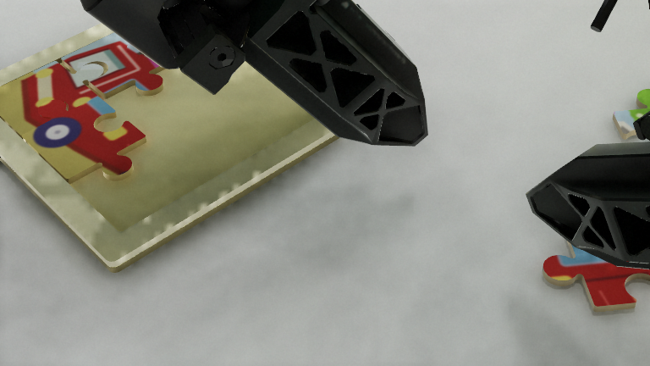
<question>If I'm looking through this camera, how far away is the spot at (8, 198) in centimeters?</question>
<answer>about 30.9 cm</answer>
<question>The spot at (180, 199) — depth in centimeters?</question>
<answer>about 29.7 cm</answer>
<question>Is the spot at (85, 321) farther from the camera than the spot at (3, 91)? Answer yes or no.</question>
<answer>no</answer>
